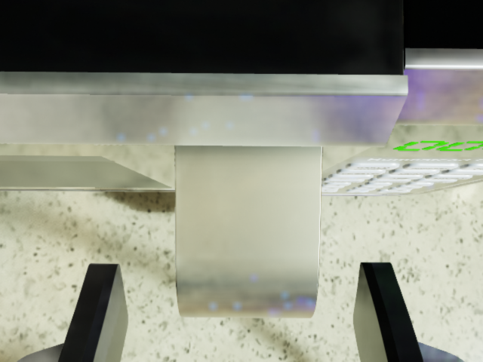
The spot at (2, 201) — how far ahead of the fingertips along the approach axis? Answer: 19.1 cm
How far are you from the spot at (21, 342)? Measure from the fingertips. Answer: 26.4 cm
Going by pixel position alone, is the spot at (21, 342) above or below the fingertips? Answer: below
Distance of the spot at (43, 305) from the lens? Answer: 36.5 cm
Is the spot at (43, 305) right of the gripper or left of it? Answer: left
